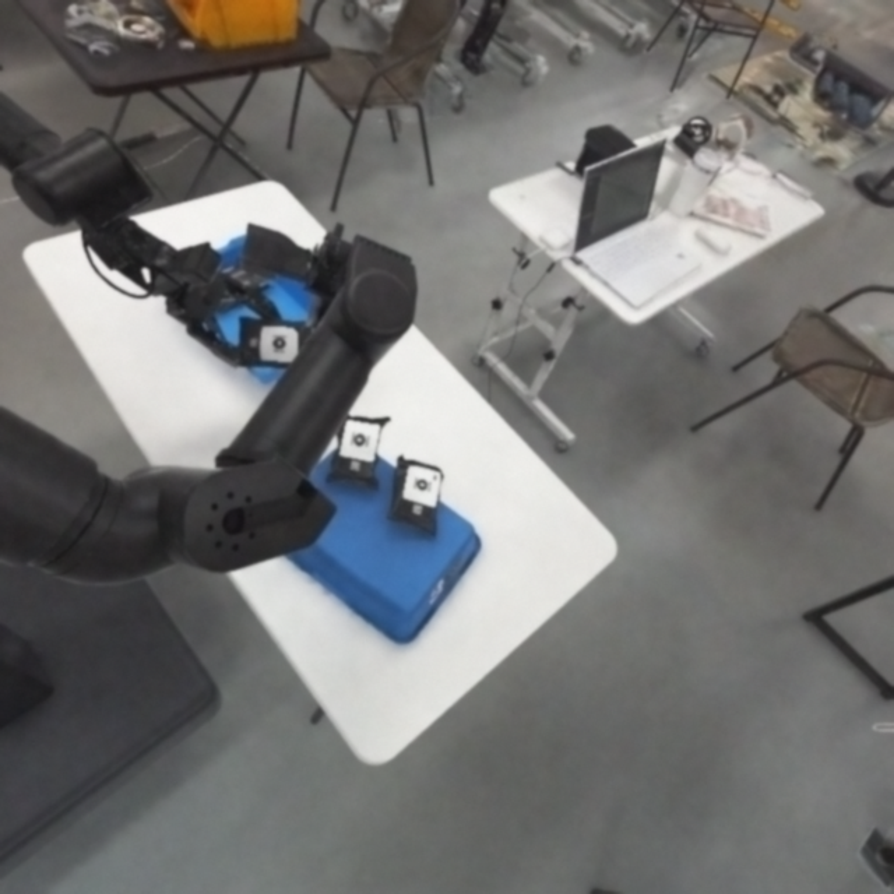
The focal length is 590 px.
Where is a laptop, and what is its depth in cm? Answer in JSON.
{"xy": [637, 277], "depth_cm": 163.0}
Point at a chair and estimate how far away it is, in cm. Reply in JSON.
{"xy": [815, 349], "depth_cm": 211.0}
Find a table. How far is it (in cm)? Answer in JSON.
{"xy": [556, 199], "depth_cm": 176.9}
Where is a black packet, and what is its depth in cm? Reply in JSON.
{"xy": [356, 470], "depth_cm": 95.0}
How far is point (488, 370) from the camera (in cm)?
230.5
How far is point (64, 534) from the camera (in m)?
0.382
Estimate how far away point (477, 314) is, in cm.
245.7
